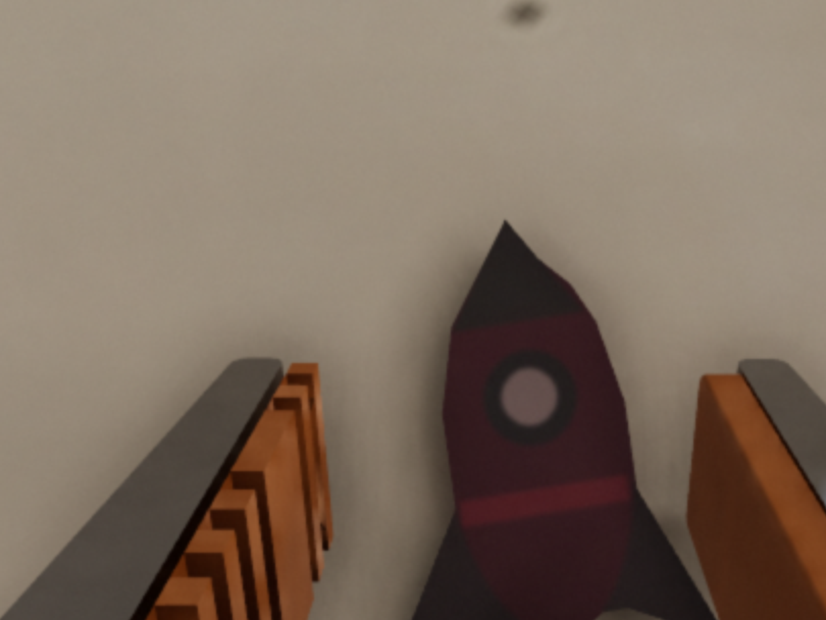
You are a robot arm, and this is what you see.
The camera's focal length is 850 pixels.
Question: If you want to line up with pixel 676,588, is it a left or a right move? Tell me briefly.
Answer: In this image, pixel 676,588 sits on the gripper's right.

Question: How far past the fingertips, in the pointing direction, is the dark red cutout at pixel 537,476? Answer in a sentence.
Answer: Only counting the approach direction, the dark red cutout at pixel 537,476 is forward of the fingertip plane by 1.1 cm.

Question: gripper axis vs pixel 598,570: inside 3.3 cm?
Answer: Yes

Question: lateral delta fingertips to the dark red cutout at pixel 537,476
Answer in a sentence.
Answer: I need to move sideways to line up with the dark red cutout at pixel 537,476, and the move is 0.3 cm right.

Question: Going 2 cm along the direction the fingers point: short of pixel 641,514 still?
Answer: No

Question: Which way is pixel 641,514 from the gripper, left or right? Answer in a sentence.
Answer: To line up with pixel 641,514, the gripper must shift right.

Question: What is the projected distance from the fingertips to pixel 676,588 along the approach direction? Answer in a sentence.
Answer: Along where the gripper points, the separation between its tips and pixel 676,588 is 0.5 cm.

